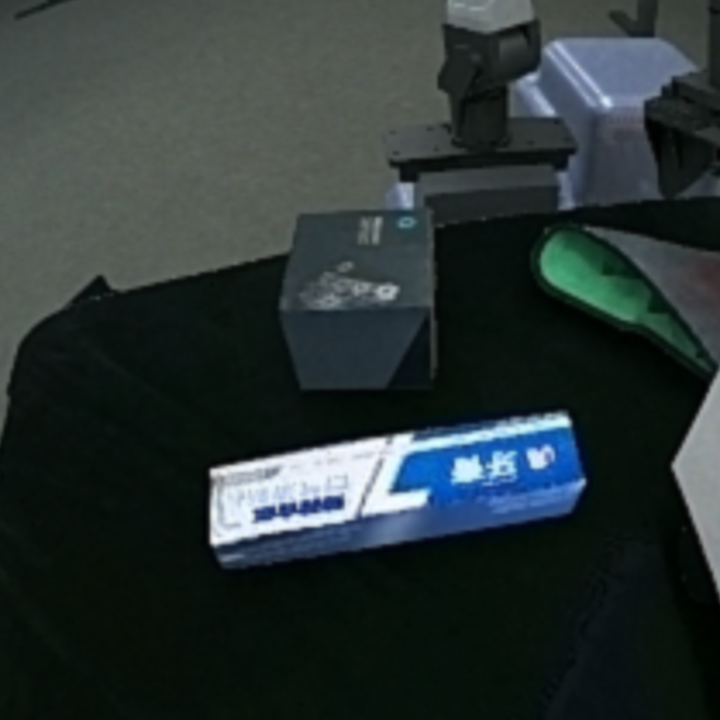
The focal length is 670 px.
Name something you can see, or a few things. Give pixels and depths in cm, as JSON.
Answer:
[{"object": "dark grey box", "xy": [339, 325], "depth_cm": 45.1}]

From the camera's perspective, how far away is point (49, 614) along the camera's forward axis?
0.41 metres

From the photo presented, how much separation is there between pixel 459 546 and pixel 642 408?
0.18 m

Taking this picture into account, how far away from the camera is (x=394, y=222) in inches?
19.34

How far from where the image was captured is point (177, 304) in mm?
593

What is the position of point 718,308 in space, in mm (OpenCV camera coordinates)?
(284, -50, 482)

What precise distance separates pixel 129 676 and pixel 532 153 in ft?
1.98

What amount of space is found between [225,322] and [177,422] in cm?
10.6

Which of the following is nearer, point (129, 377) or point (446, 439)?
point (446, 439)

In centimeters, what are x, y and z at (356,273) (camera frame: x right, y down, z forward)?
(-0.2, -5.9, 45.9)

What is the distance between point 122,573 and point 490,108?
533 mm

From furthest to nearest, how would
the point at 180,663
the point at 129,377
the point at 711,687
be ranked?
the point at 129,377, the point at 180,663, the point at 711,687

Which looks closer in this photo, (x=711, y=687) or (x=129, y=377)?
(x=711, y=687)

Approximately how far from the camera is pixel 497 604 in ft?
1.26

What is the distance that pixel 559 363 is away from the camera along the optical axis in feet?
1.64

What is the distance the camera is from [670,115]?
40.6 centimetres

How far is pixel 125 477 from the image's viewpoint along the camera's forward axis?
1.568 ft

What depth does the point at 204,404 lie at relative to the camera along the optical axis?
51.3cm
